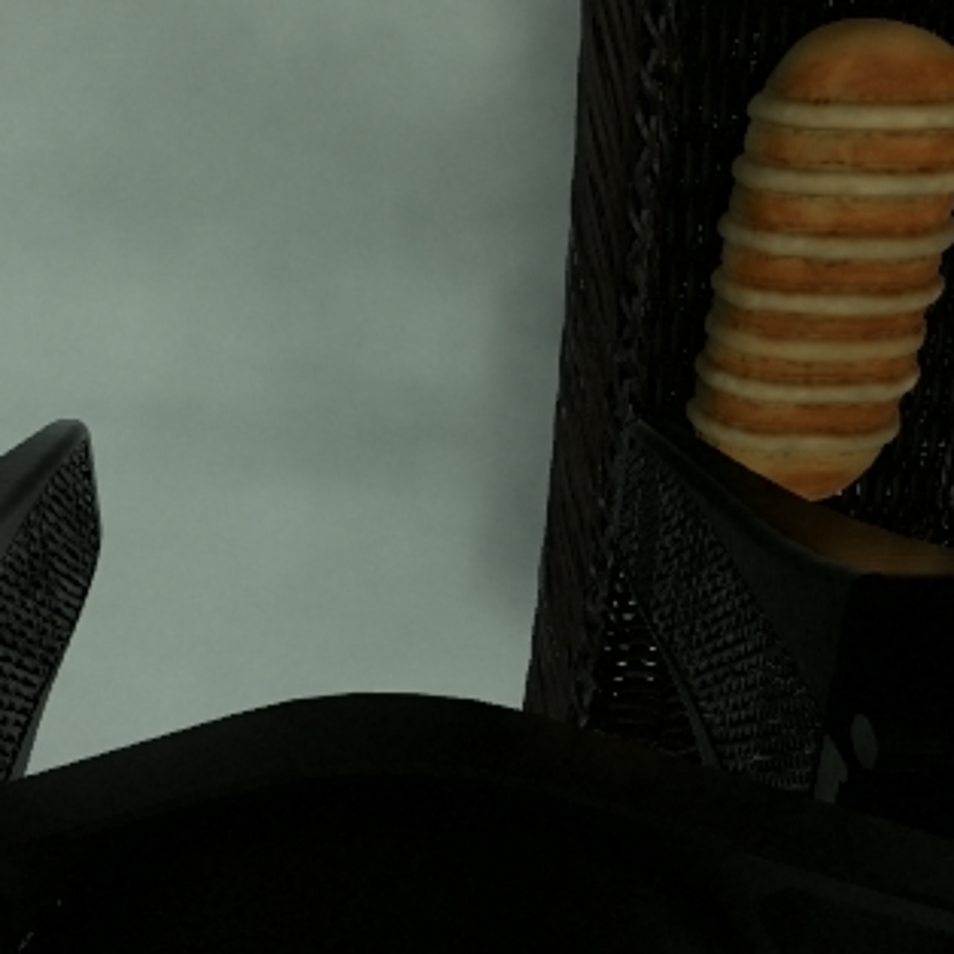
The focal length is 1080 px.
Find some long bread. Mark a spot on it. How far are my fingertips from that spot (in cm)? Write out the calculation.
Where the fingertips would meet: pixel (363, 487), depth ≈ 16.5 cm
Long bread: pixel (861, 180), depth ≈ 29.1 cm
Forward = object depth - fingertip depth = 29.1 - 16.5 = 12.6 cm
Right of the fingertips ≈ 13.6 cm
Down from the fingertips ≈ -6.3 cm
Straight-line distance = √(forward² + right² + down²) = √(12.6² + 13.6² + (-6.3)²) = 19.6 cm
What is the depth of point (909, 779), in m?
0.10
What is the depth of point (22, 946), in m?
0.07
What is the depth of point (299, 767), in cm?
6.8
